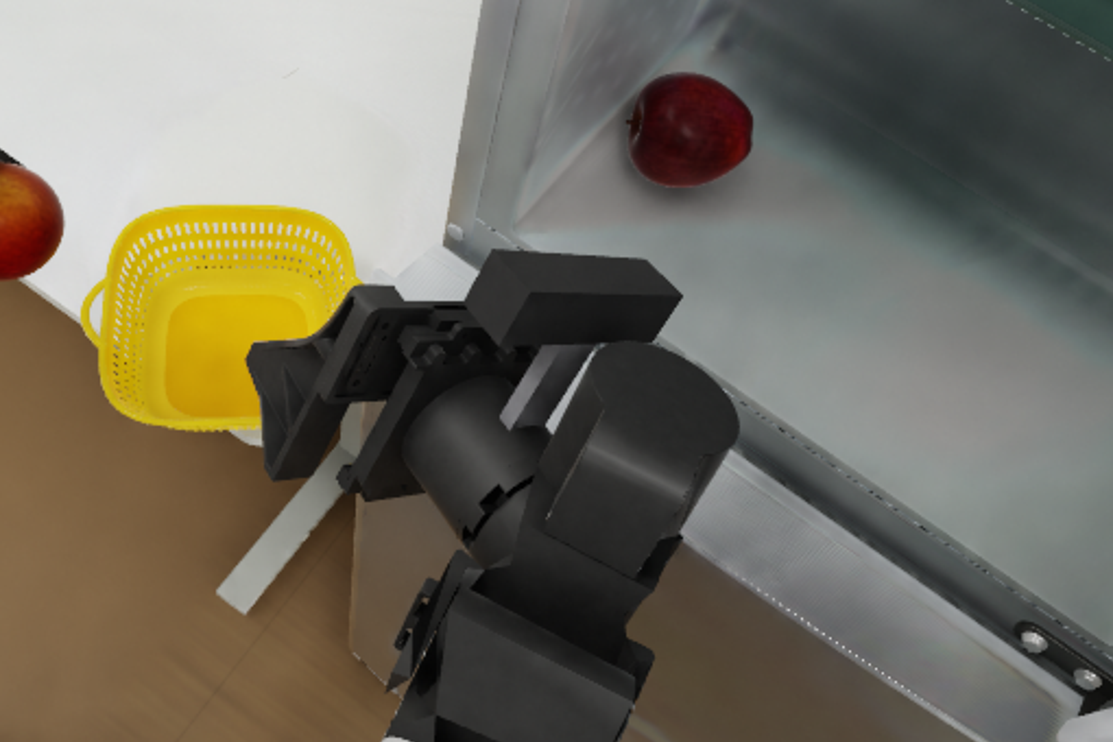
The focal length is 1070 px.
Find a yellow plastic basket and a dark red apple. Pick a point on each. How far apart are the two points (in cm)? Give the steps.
Yellow plastic basket: pixel (173, 372), depth ≈ 90.3 cm
Dark red apple: pixel (666, 147), depth ≈ 63.3 cm
Offset across the image ≈ 40.9 cm
Depth offset = 90.3 − 63.3 = 27.0 cm
Total distance = √(offset across the image² + depth offset²) = √(40.9² + 27.0²) = 49.0 cm
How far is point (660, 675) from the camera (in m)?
0.795
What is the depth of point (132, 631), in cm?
152.3
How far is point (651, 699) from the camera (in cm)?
84.6
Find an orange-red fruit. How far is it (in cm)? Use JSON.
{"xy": [22, 210], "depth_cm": 62.0}
